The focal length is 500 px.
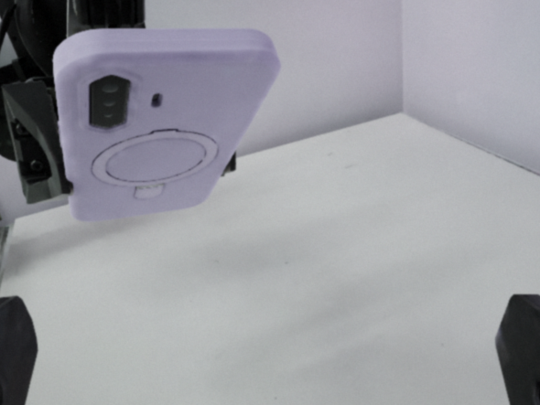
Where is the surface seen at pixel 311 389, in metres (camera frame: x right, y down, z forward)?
(0.035, 0.157, 0.418)

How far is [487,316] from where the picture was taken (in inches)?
18.17

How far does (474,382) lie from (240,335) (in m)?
0.21

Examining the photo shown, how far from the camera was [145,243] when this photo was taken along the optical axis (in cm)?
66.6

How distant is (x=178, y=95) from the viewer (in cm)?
17.4

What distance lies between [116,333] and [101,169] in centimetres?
34.8

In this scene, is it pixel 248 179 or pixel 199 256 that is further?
pixel 248 179

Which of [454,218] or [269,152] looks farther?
[269,152]

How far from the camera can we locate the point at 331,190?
72.0cm

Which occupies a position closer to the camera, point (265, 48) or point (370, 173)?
point (265, 48)

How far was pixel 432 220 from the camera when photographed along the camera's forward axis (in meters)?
0.61

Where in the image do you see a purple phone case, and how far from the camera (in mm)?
(171, 135), 201 mm

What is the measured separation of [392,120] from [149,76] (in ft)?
2.69

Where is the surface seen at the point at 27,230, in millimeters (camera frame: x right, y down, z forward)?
(-367, 43, 749)

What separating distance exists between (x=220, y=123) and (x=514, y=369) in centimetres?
14.3

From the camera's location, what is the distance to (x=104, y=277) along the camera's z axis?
60.9cm

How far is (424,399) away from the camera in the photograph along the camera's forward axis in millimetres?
394

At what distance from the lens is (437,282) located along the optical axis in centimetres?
51.2
